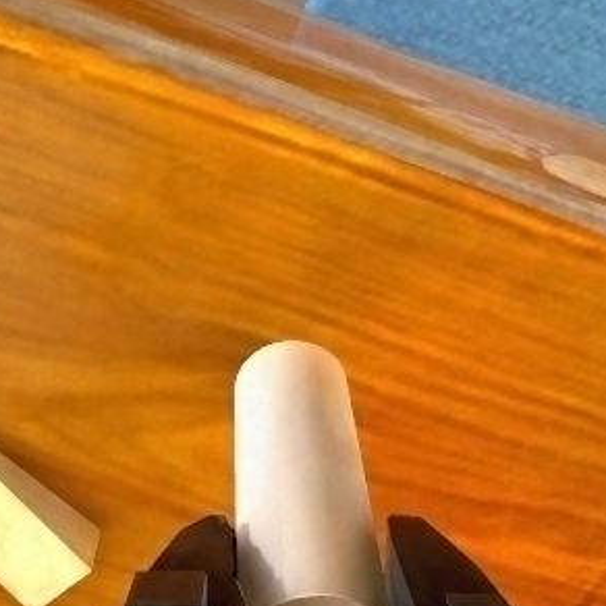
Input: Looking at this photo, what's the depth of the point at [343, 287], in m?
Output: 0.278
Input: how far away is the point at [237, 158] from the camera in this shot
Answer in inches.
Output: 10.2
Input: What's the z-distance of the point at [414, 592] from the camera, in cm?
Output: 16.1
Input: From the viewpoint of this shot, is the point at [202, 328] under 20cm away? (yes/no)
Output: no
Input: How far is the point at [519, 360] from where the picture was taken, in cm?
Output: 29.3
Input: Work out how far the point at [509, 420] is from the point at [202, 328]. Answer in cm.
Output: 10.3
